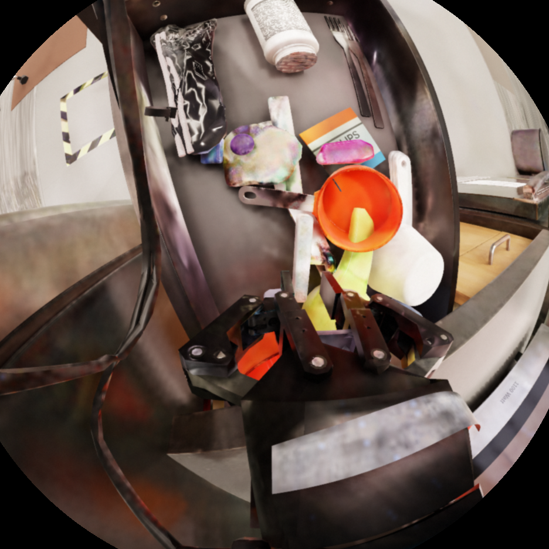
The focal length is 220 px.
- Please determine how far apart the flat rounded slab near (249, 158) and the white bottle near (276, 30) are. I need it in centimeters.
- Estimated: 12.9 cm.
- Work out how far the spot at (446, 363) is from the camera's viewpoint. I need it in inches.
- It's 4.9 in away.
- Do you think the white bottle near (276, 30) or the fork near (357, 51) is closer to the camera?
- Pretty sure it's the white bottle.
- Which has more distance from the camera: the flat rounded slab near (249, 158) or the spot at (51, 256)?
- Farther: the flat rounded slab near (249, 158)
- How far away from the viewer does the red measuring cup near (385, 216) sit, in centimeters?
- Roughly 18.7 cm.
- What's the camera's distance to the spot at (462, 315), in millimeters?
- 152 mm, roughly.
